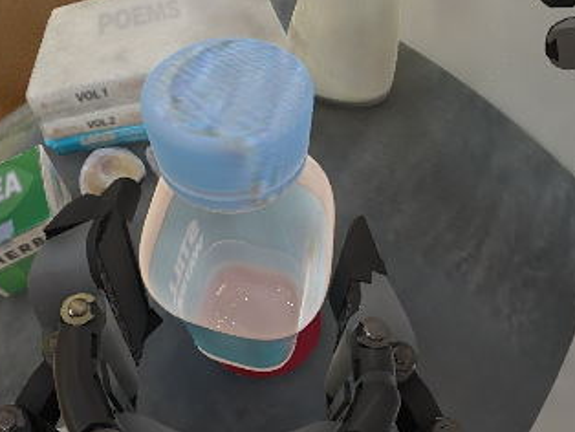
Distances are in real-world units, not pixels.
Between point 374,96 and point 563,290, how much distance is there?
0.279 meters

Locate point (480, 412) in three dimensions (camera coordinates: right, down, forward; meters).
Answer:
(0.157, 0.152, 0.241)

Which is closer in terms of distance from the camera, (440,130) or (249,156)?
(249,156)

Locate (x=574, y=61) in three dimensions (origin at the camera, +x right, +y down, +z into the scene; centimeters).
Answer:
(13.0, -6.6, 12.3)

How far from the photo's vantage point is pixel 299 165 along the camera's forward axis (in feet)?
0.228

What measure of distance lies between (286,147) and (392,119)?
348mm

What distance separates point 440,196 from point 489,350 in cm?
14.6

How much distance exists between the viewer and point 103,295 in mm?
81

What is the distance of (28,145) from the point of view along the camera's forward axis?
0.314 metres

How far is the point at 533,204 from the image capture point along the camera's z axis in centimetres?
34.8

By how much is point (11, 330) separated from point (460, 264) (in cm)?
37.7

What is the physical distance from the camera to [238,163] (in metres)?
0.057

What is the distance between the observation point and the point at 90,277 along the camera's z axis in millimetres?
78

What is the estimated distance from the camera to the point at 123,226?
0.321ft

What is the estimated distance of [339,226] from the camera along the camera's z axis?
30.7cm

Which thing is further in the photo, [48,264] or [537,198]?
[537,198]

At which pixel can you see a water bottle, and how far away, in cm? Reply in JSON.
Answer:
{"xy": [240, 282], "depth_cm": 8.3}

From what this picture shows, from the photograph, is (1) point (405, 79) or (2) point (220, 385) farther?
(1) point (405, 79)
